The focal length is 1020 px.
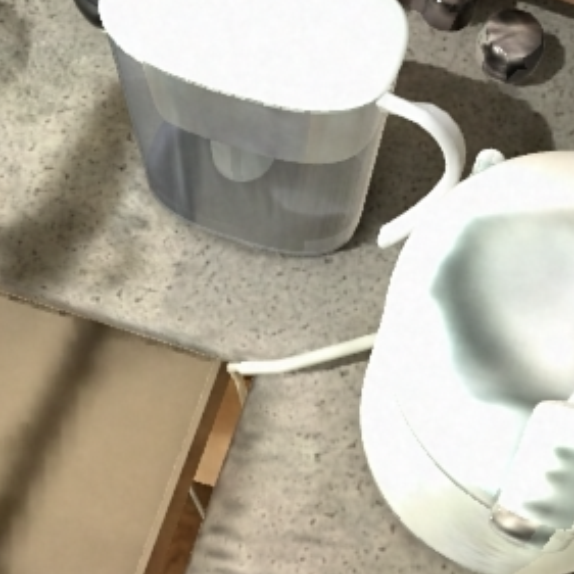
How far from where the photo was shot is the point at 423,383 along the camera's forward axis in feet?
1.994

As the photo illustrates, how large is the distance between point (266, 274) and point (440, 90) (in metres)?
0.254

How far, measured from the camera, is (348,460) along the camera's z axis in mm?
831

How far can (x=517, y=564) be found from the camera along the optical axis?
71.4 centimetres

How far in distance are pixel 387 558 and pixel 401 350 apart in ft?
0.823

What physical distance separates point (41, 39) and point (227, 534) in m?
0.499

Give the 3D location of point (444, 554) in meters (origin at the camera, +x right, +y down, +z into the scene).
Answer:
(0.120, 0.204, 0.769)

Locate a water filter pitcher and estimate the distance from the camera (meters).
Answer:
(223,158), 0.769 meters

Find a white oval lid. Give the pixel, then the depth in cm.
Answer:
[309, 39], 69.2 cm

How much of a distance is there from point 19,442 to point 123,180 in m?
0.265

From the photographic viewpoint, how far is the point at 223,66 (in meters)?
0.683

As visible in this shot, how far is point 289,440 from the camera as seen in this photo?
0.836 meters

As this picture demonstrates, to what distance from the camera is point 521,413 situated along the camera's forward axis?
592 millimetres

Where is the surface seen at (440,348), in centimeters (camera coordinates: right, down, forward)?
(9.2, 3.7, 61.0)

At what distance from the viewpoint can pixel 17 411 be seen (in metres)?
0.979

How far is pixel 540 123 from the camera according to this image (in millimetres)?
964
